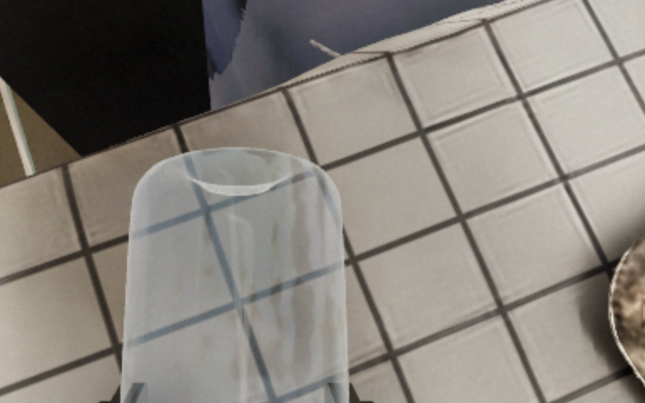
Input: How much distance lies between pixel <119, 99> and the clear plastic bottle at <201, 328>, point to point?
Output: approx 33.5 centimeters
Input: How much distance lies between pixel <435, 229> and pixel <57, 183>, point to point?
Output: approx 15.0 centimeters
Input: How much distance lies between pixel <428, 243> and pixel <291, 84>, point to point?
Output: approx 8.5 centimeters
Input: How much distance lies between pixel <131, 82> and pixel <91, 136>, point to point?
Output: approx 9.4 centimeters
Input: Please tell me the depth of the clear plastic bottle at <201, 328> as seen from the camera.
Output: I'd estimate 9.8 centimeters.
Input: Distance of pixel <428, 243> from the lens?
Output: 19.9 centimeters or so.
